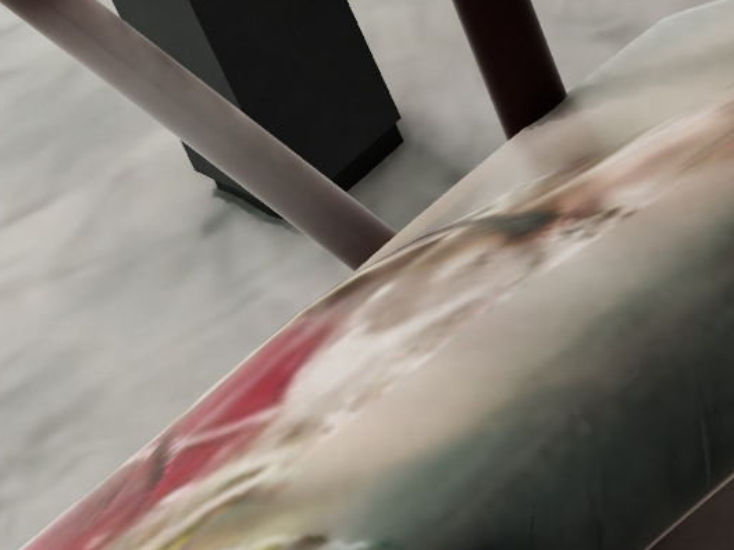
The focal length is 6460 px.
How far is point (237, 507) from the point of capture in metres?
1.204

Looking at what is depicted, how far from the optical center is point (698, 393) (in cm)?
118.8

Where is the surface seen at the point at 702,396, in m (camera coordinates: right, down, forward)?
(0.062, 0.022, 1.188)

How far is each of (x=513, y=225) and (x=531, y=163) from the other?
0.075 m

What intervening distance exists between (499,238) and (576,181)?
27mm

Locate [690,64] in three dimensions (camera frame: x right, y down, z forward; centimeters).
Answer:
(6.7, -4.4, 134.3)

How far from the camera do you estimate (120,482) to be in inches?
49.48

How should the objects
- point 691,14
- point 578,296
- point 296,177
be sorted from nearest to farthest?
point 578,296 → point 691,14 → point 296,177

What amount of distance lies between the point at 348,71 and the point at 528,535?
21.89 inches

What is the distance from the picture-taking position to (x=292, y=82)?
1701mm

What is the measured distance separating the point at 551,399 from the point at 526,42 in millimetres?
215

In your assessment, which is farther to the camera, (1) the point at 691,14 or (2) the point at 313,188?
(2) the point at 313,188

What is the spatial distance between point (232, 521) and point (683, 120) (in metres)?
0.145

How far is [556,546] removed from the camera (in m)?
1.173

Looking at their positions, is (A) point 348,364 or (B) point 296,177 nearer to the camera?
(A) point 348,364

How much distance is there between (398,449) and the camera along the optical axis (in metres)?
1.191

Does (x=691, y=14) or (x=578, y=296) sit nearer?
(x=578, y=296)

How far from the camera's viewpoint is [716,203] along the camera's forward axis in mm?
1223

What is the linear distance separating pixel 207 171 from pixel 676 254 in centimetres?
54.0

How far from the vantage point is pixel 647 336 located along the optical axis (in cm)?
118.5

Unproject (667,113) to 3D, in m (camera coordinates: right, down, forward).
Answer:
(0.060, -0.033, 1.300)

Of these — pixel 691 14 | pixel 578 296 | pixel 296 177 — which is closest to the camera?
pixel 578 296

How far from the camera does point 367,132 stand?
1.723 metres
